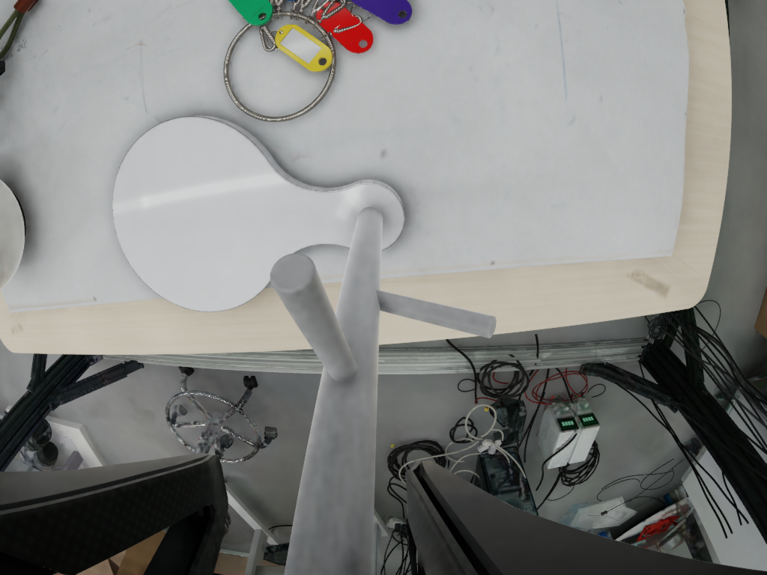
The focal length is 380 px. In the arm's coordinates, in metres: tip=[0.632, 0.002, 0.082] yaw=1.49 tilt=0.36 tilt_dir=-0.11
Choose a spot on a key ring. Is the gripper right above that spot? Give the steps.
Key ring: pixel (341, 22)
Going straight down, the gripper lands at: (336, 377)
Error right in the image ≈ -0.018 m
Error up in the image ≈ 0.139 m
Image right, in the arm's axes = (cos(yaw), sin(yaw)) = (cos(1.49), sin(1.49)) = (0.081, 0.997)
Image up, in the arm's axes = (-sin(yaw), cos(yaw)) = (-0.997, 0.081)
Move = error right × image right + error up × image up = -0.018 × (0.081, 0.997) + 0.139 × (-0.997, 0.081) = (-0.140, -0.007) m
Target = tip + move = (0.632, 0.002) + (-0.140, -0.007) = (0.492, -0.005) m
Distance to move = √((-0.140)² + (-0.007)²) = 0.140 m
Lined up (within 0.02 m)? 0.140 ≥ 0.02, so no
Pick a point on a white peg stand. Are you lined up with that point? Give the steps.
White peg stand: pixel (225, 205)
Going straight down, the gripper lands at: (336, 377)
Error right in the image ≈ -0.109 m
Error up in the image ≈ 0.007 m
Image right, in the arm's axes = (cos(yaw), sin(yaw)) = (cos(1.49), sin(1.49)) = (0.081, 0.997)
Image up, in the arm's axes = (-sin(yaw), cos(yaw)) = (-0.997, 0.081)
Move = error right × image right + error up × image up = -0.109 × (0.081, 0.997) + 0.007 × (-0.997, 0.081) = (-0.016, -0.108) m
Target = tip + move = (0.632, 0.002) + (-0.016, -0.108) = (0.616, -0.106) m
Distance to move = √((-0.016)² + (-0.108)²) = 0.109 m
Lined up (within 0.02 m)? 0.109 ≥ 0.02, so no
